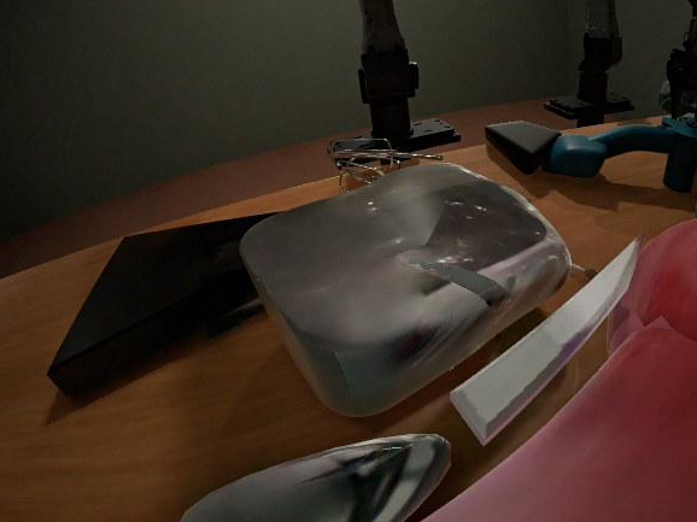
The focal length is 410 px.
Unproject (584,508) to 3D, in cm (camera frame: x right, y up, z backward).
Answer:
(6.2, -6.6, -8.1)

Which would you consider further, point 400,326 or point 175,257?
point 175,257

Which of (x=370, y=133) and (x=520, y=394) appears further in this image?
(x=370, y=133)

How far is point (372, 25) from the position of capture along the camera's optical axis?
1.662ft

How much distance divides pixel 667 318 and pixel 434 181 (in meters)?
0.200

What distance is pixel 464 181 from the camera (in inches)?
12.07

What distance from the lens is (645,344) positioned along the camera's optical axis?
0.130 meters

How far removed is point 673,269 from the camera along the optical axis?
0.146m

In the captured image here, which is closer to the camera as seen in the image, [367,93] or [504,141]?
[504,141]

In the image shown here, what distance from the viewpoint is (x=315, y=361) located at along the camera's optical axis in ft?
0.653

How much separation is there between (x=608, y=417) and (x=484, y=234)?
0.541 feet

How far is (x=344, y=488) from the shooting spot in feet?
0.520

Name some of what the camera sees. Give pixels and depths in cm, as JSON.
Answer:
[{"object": "black box", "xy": [195, 277], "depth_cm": 35.8}, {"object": "plastic wrapped package", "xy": [417, 265], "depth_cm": 21.9}]

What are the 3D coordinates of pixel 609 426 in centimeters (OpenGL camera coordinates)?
(8.0, -5.2, -10.0)

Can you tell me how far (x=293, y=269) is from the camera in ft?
0.772

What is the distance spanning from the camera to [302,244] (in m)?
0.254

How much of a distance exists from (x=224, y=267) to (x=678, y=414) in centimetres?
35.2

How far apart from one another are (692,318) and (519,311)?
5.16 inches
